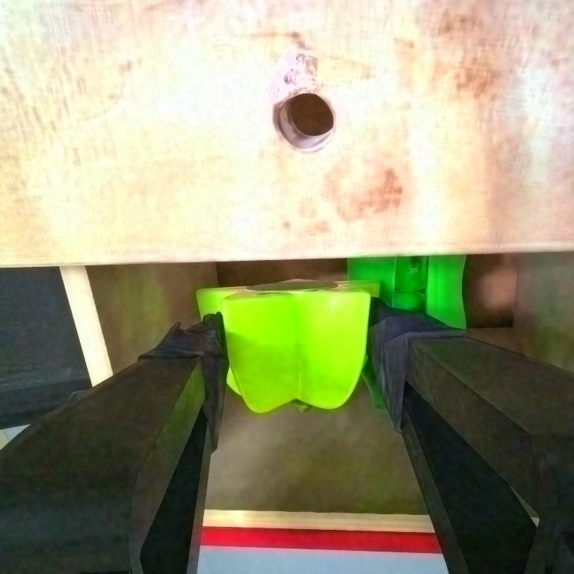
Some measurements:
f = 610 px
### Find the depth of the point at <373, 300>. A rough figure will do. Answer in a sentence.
Its depth is about 14cm.

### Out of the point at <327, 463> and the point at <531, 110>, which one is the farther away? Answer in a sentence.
The point at <327, 463> lies farther out.

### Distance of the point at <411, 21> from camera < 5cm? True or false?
False.

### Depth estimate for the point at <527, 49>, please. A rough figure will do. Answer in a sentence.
I'd say 8cm.

